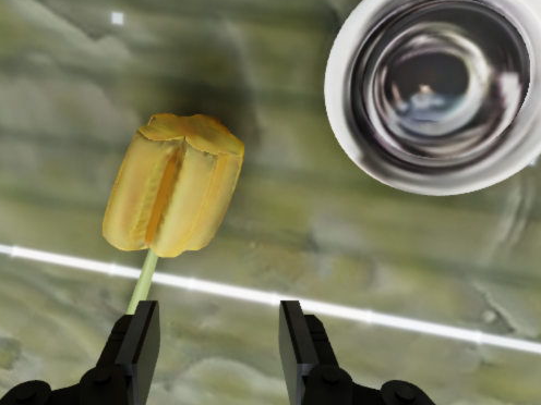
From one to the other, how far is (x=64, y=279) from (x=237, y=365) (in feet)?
0.411

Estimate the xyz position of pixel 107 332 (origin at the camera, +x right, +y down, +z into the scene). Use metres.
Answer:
(-0.110, 0.087, 0.287)

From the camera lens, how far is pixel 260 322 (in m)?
0.273

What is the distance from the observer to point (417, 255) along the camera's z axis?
24.6 centimetres

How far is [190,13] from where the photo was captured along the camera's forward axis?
19.8 centimetres

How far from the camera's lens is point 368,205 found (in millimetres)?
235

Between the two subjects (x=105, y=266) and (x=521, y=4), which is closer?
(x=521, y=4)

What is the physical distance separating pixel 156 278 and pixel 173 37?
14.5cm

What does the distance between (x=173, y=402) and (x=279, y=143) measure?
20.4 centimetres

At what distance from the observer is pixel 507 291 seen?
0.826 ft

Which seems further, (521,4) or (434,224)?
(434,224)

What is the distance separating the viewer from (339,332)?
27.2 centimetres

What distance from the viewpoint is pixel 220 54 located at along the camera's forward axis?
0.206 metres

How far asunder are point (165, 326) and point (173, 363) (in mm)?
30

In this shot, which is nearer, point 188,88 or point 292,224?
point 188,88

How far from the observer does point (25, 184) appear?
244mm

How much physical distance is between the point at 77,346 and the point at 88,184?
0.125 m

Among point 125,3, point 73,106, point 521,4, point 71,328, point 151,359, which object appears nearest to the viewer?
point 151,359

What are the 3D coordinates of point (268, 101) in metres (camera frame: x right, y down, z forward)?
(-0.001, -0.052, 0.214)

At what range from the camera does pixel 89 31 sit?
204 mm

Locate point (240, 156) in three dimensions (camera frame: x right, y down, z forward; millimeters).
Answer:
(-14, -22, 196)

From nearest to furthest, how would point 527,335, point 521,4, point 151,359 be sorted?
point 151,359 < point 521,4 < point 527,335

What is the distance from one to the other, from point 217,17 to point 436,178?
12.9cm
